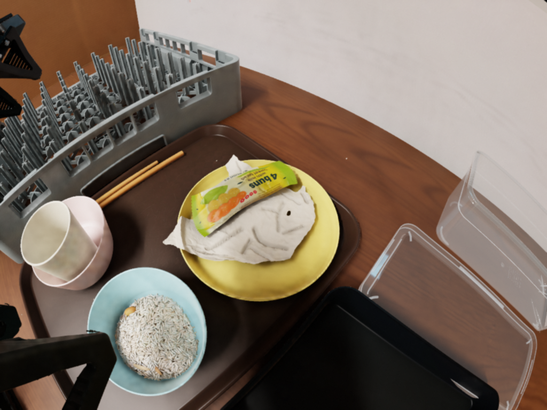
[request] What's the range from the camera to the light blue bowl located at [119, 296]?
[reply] 21.2cm
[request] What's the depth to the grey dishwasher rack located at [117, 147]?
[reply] 29.2cm
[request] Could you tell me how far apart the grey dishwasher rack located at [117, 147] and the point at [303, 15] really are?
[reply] 39.9cm
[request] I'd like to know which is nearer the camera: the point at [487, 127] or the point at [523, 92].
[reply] the point at [523, 92]
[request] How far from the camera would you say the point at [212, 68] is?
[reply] 42.7cm
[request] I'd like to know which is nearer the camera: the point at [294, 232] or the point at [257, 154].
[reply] the point at [294, 232]
